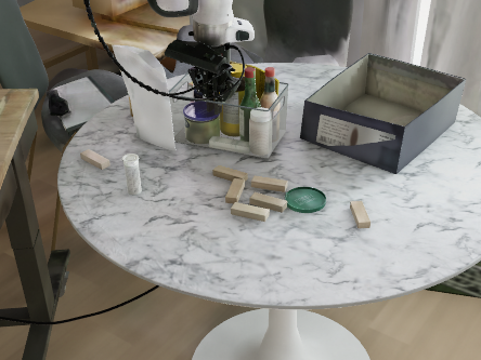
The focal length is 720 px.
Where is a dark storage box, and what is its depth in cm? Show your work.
Position in the image: (351, 108)
Edge pixels: (313, 93), (446, 130)
Size in the image = sqrt((446 - 313)**2 + (130 - 93)**2) = 138 px
Real size ~ 33.6 cm
Distance from the camera = focal length * real size / size in the image = 720 * 33.6 / 138 = 175.3 cm
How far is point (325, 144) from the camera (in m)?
1.687
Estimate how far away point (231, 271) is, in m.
1.328
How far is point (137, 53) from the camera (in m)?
1.553
